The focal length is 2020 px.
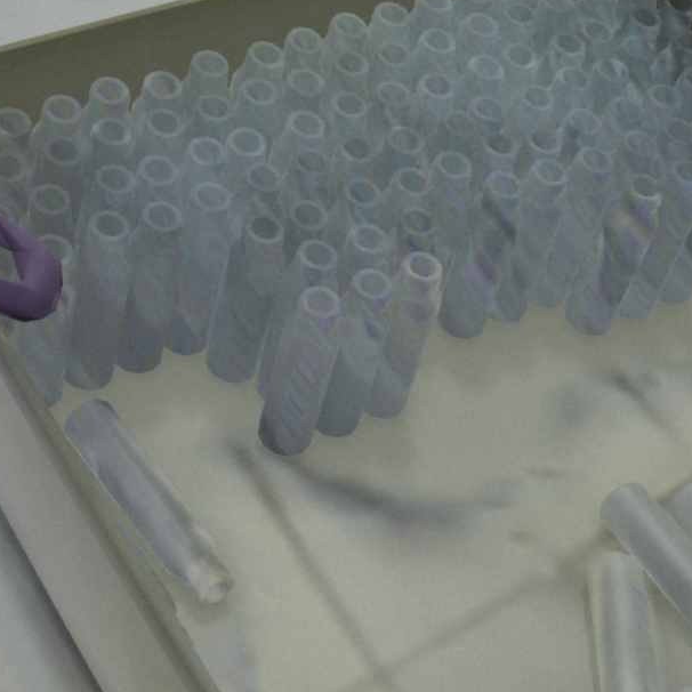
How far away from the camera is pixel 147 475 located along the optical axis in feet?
1.820

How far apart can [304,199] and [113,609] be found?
0.137m

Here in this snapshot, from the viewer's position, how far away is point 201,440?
585 mm

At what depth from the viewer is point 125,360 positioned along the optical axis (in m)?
0.588

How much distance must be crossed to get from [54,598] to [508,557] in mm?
132

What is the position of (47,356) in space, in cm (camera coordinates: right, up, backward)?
(-8.2, -0.3, -55.8)

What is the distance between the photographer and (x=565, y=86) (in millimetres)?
614

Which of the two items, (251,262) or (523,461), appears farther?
(523,461)

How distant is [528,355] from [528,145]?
0.070 m

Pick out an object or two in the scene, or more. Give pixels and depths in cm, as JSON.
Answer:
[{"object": "standing empty vial", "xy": [633, 222], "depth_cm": 59.6}]

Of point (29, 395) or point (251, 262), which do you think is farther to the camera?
point (251, 262)

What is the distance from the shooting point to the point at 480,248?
0.592 metres

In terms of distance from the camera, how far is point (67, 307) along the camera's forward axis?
0.545 metres

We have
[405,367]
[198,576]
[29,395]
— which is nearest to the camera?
[29,395]

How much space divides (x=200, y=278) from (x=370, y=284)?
51mm

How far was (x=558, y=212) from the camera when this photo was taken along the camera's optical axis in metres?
0.594

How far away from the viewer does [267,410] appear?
57.4 cm

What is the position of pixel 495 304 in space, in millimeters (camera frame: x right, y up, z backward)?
(46, 13, -625)
